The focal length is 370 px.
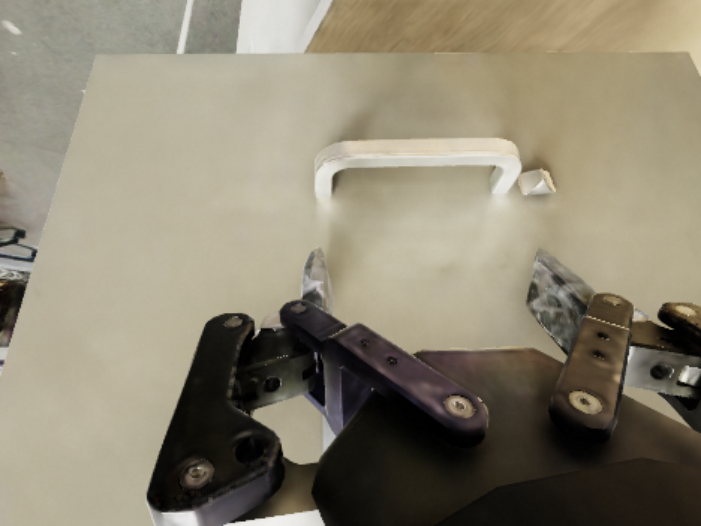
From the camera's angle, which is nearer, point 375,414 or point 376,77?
point 375,414

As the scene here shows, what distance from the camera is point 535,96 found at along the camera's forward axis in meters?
0.207

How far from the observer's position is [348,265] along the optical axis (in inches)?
6.68

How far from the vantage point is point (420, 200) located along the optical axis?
7.19 inches

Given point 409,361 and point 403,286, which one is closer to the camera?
point 409,361

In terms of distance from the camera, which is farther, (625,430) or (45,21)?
(45,21)

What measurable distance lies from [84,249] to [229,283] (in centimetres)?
7.0

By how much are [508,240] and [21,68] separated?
6.327ft

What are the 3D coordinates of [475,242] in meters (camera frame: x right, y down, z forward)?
(0.059, -0.010, 0.175)

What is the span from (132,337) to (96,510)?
2.42 inches

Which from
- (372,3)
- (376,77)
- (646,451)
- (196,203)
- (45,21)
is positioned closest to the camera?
(646,451)

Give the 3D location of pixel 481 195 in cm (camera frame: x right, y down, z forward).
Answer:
(6.5, -3.3, 18.4)

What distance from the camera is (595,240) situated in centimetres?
17.6

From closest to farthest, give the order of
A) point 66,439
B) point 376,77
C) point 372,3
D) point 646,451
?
1. point 646,451
2. point 66,439
3. point 376,77
4. point 372,3

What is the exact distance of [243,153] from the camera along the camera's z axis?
19.1 centimetres

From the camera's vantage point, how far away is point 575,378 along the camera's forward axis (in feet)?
0.266

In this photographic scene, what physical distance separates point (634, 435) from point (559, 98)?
0.629 ft

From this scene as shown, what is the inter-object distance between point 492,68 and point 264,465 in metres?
0.230

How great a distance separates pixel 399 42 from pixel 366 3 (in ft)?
0.162

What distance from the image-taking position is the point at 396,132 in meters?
0.197

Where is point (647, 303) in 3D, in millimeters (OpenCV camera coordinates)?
(132, 18, 165)

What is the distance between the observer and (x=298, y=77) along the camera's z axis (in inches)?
8.27

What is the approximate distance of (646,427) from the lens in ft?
0.254
